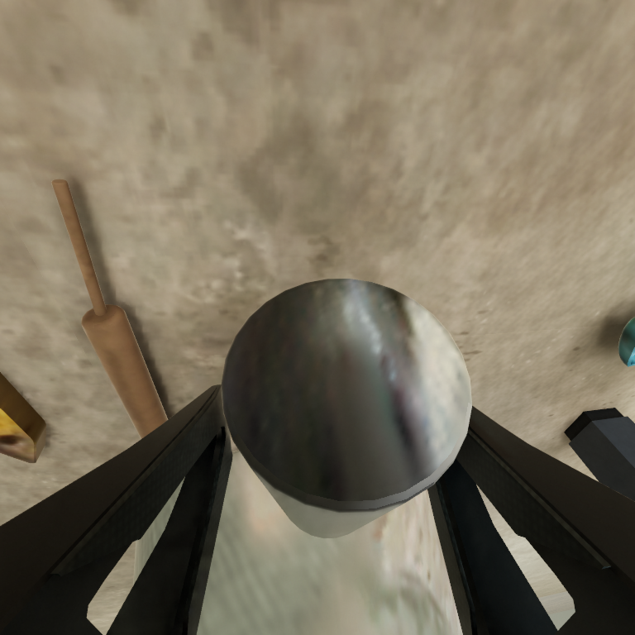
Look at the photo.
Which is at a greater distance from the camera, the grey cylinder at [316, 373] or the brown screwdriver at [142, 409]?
brown screwdriver
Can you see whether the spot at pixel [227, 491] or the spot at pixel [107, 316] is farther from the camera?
spot at pixel [227, 491]
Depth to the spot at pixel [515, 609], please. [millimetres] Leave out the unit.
67
